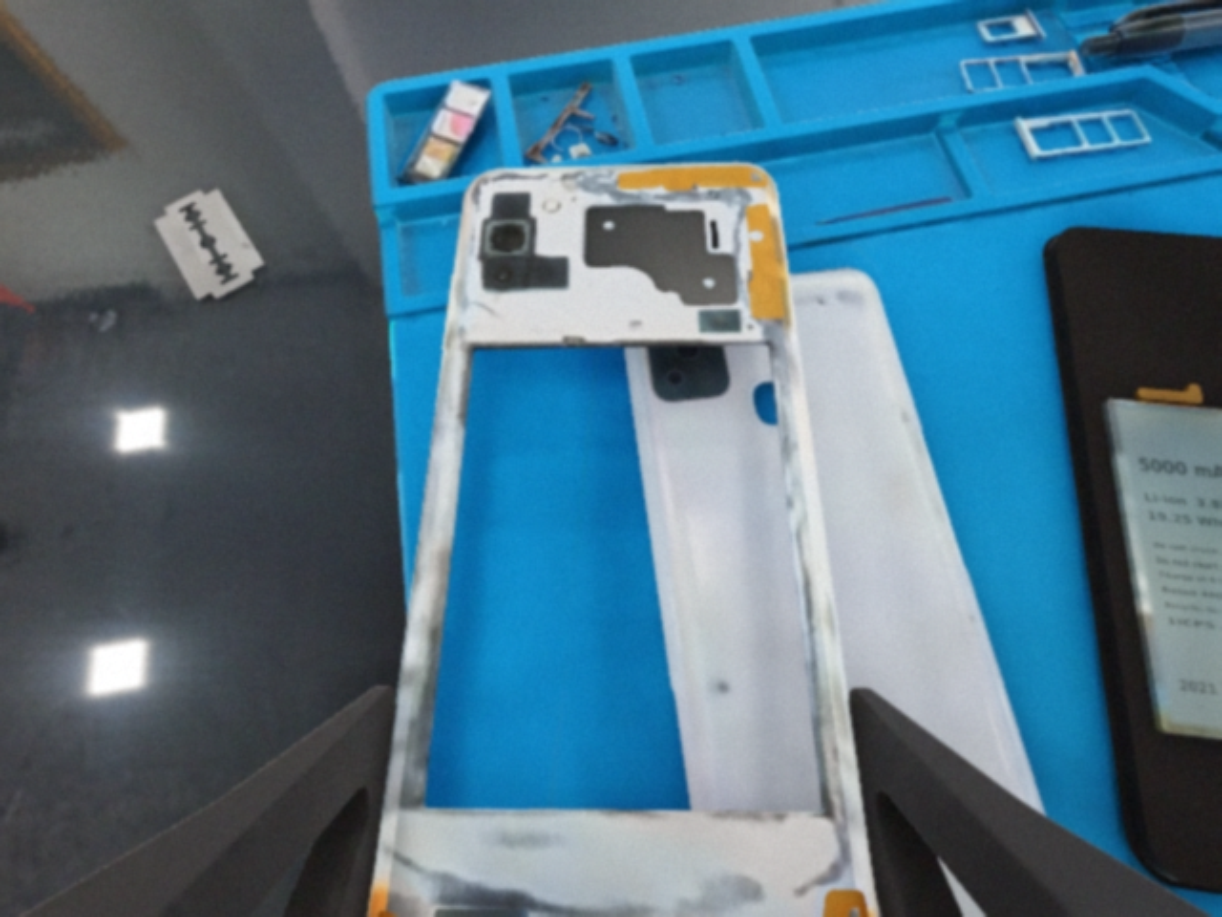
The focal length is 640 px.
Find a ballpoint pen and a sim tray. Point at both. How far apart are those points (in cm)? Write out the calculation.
Ballpoint pen: at (1171, 35), depth ≈ 20.2 cm
Sim tray: at (1075, 119), depth ≈ 20.2 cm
Gap across the image ≈ 4.0 cm
Depth gap = 20.2 - 20.2 = 0.0 cm
Distance = √(gap across the image² + depth gap²) = √(4.0² + 0.0²) = 4.0 cm
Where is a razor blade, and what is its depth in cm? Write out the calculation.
Pixel: (243, 249)
Edge pixels: (175, 261), (240, 225)
Apparent span = √((240 - 175)² + (261 - 225)²) = 74 px
Physical span ≈ 2.2 cm
Depth = focal length × physical span / apparent span = 640 × 2.2 / 74 = 19.0 cm
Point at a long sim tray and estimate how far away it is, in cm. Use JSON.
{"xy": [1064, 58], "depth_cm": 21.2}
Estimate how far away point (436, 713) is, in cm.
14.6
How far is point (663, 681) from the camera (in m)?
0.147
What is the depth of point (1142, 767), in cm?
13.2
